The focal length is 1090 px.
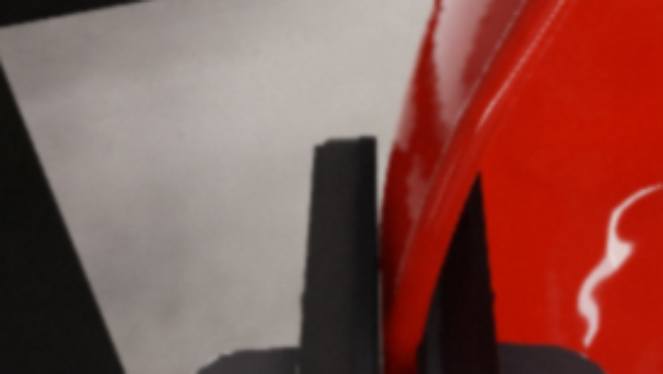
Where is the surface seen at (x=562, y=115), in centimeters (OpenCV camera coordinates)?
(3.5, -1.1, 16.5)

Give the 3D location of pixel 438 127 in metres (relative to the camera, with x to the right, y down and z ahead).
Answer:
(0.009, -0.005, 0.092)

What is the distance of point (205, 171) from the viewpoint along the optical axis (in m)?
1.071

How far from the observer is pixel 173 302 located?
3.833ft

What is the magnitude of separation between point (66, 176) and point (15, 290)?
45.6cm

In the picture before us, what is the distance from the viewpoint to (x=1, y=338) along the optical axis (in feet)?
1.756

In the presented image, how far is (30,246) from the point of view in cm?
58.3

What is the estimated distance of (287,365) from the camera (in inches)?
3.98

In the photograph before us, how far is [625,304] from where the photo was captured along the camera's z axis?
0.595 feet

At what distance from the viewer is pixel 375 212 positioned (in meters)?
0.110

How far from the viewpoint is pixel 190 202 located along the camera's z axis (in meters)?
1.089

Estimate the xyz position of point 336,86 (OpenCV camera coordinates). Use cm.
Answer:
(0.5, -10.0, 107.4)

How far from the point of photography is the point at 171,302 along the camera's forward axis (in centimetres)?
116.7
